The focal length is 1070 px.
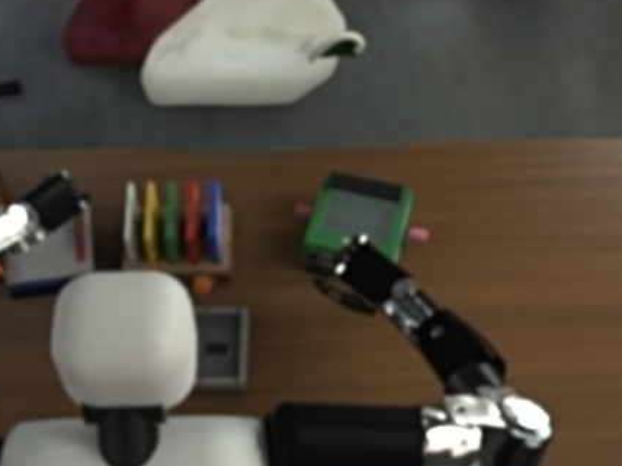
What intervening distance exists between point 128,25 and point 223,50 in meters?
0.318

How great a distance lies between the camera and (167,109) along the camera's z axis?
2979 millimetres

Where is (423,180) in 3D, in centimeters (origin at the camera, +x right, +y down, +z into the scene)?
(19.9, -9.3, 190.8)

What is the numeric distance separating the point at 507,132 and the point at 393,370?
54.78 inches

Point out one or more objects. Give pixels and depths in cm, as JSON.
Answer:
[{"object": "yellow gauge", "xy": [151, 205], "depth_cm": 173.5}, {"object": "blue gauge", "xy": [217, 253], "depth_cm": 173.8}, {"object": "red gauge", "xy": [192, 209], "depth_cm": 172.6}]

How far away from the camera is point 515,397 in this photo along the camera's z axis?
1312 millimetres

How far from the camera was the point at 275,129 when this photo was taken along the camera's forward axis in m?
2.939

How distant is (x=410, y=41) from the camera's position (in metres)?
3.126

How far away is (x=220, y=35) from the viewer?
2.704m

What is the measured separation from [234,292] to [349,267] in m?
0.344

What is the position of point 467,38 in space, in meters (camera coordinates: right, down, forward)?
(0.452, -0.564, 3.132)

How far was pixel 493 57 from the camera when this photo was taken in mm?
3091

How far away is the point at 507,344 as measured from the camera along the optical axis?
5.661ft

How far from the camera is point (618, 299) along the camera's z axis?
69.83 inches

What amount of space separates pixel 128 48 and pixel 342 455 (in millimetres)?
1976

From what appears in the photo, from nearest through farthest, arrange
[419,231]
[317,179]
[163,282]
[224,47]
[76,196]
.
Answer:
[163,282]
[76,196]
[419,231]
[317,179]
[224,47]

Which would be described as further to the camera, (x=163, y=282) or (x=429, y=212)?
(x=429, y=212)

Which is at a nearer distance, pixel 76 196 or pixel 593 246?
pixel 76 196
